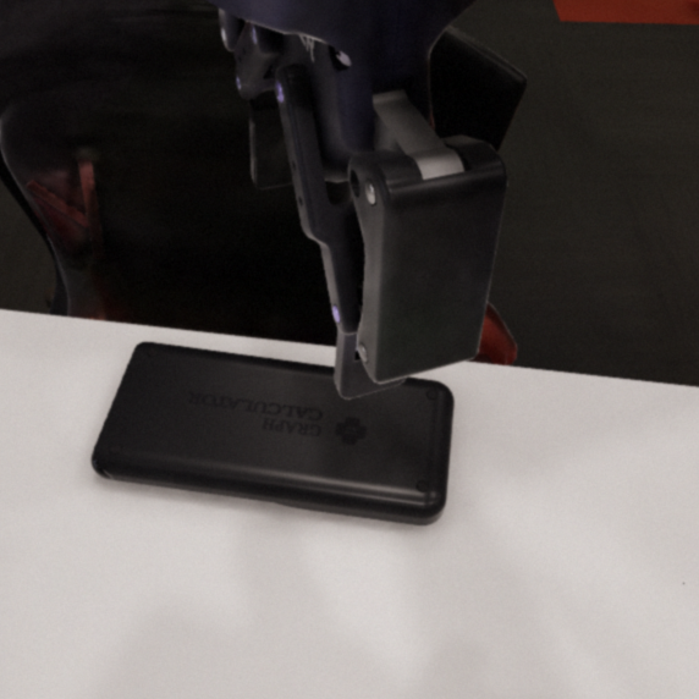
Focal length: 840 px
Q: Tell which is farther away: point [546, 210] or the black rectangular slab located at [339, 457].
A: point [546, 210]
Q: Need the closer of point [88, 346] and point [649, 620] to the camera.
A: point [649, 620]
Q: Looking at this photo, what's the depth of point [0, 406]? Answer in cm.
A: 49.9cm
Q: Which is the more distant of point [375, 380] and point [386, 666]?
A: point [386, 666]
